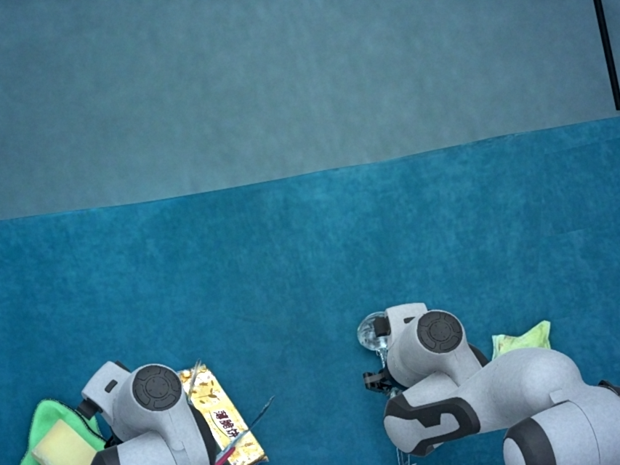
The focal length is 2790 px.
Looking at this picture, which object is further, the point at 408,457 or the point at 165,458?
the point at 408,457

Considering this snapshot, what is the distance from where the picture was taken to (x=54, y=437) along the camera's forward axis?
14.116 feet

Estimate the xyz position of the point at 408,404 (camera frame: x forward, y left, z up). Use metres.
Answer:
(4.140, -0.146, -0.255)

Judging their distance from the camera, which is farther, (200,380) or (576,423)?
(200,380)

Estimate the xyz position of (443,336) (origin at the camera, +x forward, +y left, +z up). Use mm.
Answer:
(4151, -198, -154)

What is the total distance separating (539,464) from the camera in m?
3.777

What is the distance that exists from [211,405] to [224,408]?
0.074 feet

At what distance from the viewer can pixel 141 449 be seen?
3.853 metres

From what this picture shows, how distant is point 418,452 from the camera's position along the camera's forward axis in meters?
4.159

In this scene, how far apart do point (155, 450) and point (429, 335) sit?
514 mm

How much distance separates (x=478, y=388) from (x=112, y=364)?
0.525m

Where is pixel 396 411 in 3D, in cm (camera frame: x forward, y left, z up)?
(414.9, -12.8, -26.6)

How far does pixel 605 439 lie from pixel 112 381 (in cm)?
71.2

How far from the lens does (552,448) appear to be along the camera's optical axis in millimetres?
3783

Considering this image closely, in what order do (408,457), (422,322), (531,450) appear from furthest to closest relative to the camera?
1. (408,457)
2. (422,322)
3. (531,450)

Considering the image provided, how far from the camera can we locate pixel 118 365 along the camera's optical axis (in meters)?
4.027

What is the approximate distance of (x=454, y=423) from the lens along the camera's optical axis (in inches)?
158.41

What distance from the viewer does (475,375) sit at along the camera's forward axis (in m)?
4.005

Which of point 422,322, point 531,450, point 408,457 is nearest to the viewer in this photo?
point 531,450

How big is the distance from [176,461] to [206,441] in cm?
5.2

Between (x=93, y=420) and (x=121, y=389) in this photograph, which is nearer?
(x=121, y=389)

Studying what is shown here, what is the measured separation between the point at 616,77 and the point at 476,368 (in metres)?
1.449

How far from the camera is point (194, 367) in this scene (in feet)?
14.520
